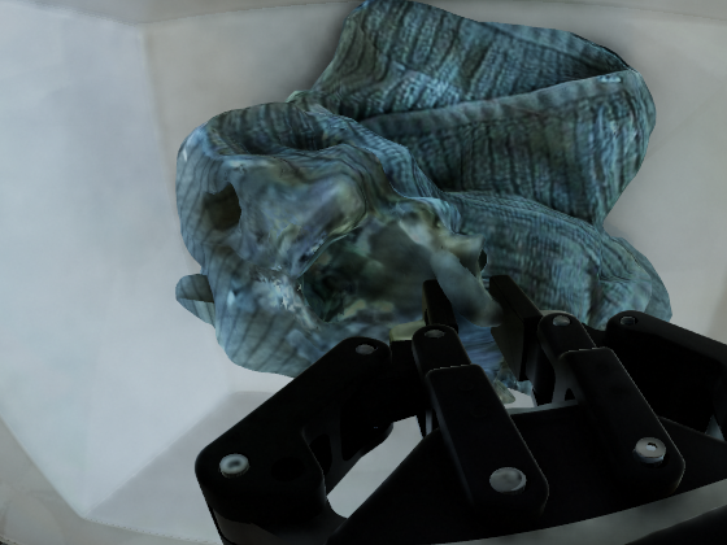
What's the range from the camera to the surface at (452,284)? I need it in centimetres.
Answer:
14.0
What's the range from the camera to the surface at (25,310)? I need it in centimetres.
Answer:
20.3
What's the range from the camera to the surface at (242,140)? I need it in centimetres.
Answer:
15.7
